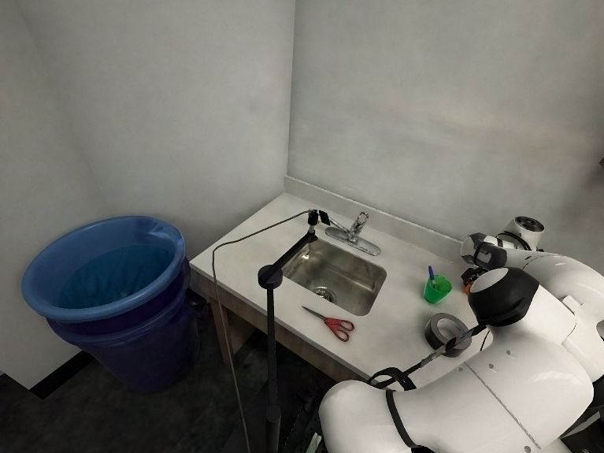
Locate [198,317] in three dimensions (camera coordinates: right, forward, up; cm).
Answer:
(-46.4, 118.7, -40.7)

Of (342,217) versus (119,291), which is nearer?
(342,217)

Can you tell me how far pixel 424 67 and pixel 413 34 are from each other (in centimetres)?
10.0

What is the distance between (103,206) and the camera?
1.227 metres

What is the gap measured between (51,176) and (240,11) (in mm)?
935

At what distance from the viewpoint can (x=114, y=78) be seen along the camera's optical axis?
95.2 centimetres

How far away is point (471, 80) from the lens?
0.785m

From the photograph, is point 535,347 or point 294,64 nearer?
point 535,347

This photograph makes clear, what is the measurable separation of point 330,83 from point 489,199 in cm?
71.1

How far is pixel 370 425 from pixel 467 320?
2.253 feet

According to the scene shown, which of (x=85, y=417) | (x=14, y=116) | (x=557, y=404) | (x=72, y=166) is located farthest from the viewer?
(x=85, y=417)

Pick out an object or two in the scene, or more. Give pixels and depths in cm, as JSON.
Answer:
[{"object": "faucet", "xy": [342, 236], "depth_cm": 113.3}, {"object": "green cup", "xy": [442, 291], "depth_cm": 92.0}, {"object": "red scissors", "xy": [331, 325], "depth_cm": 81.3}, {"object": "blue bin", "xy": [108, 286], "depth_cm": 131.0}]

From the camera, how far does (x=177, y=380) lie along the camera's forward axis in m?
1.428

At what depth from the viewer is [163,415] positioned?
1322 millimetres

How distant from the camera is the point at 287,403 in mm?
763

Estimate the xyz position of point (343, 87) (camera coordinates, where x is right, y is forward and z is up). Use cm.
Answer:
(15.7, 99.0, 51.8)

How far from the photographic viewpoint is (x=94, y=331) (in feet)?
3.089

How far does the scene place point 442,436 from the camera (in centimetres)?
32.3
